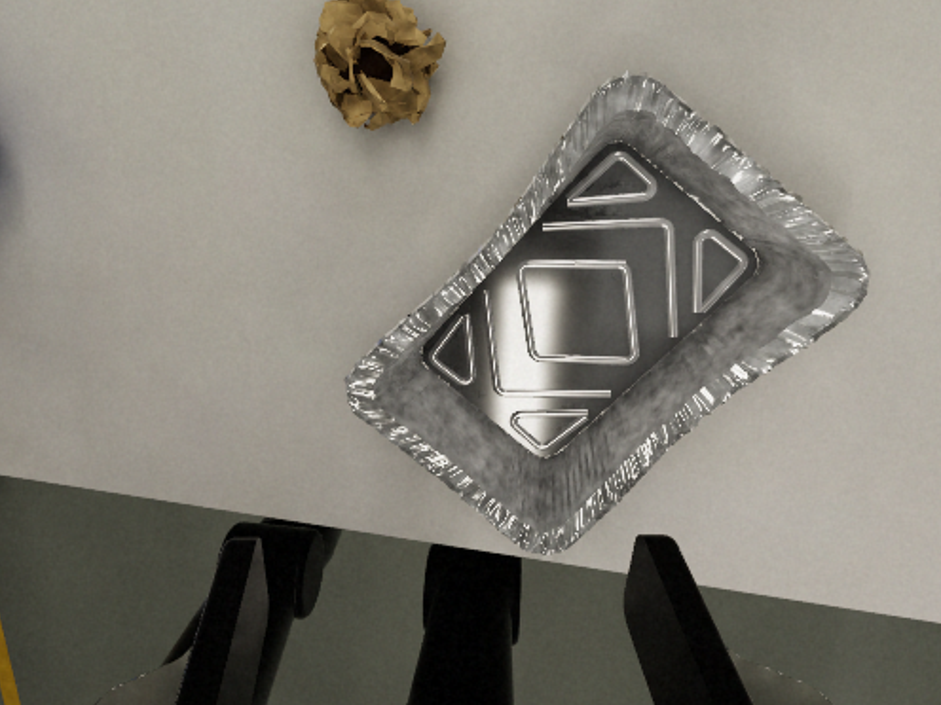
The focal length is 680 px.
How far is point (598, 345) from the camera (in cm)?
38.4
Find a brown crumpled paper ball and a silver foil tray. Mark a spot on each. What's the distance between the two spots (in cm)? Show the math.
Brown crumpled paper ball: pixel (384, 46), depth ≈ 31.4 cm
Silver foil tray: pixel (678, 224), depth ≈ 35.5 cm
Difference across the image ≈ 17.1 cm
Depth difference = 35.5 - 31.4 = 4.1 cm
Distance = √(difference across the image² + depth difference²) = √(17.1² + 4.1²) = 17.6 cm
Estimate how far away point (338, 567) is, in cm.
143.9
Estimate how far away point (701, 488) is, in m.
0.40
